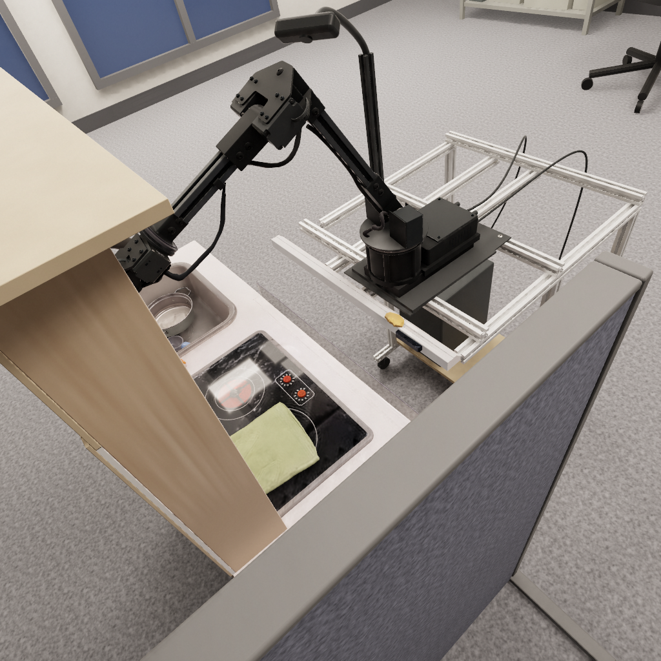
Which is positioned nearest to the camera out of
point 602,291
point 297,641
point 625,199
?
point 297,641

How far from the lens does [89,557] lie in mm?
1223

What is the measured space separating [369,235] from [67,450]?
1273 millimetres

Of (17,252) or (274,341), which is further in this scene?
(274,341)

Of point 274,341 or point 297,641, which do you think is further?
point 274,341

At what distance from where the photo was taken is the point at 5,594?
1.193 m

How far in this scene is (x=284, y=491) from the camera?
1.888ft

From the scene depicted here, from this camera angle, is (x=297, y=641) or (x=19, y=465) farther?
(x=19, y=465)

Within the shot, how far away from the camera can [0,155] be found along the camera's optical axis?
0.315m

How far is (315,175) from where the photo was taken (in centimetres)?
236.4

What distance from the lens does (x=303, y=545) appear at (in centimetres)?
28.6

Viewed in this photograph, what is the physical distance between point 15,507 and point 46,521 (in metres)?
0.127

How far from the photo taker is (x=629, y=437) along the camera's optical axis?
47.51 inches

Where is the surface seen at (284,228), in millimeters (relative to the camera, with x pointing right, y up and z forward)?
(-205, 457, 2093)

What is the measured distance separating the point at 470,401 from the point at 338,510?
0.397ft

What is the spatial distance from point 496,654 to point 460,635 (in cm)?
7.9

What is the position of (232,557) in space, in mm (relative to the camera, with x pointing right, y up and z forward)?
(-106, -244, 501)

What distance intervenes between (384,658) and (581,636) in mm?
656

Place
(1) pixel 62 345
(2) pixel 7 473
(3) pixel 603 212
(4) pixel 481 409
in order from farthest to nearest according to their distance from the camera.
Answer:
(3) pixel 603 212 → (2) pixel 7 473 → (4) pixel 481 409 → (1) pixel 62 345

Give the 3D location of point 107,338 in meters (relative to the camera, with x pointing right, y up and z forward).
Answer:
(-0.130, -0.005, 0.271)

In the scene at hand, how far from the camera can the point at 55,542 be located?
4.154 feet

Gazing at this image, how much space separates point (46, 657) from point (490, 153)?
5.070 feet

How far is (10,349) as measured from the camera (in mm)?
242
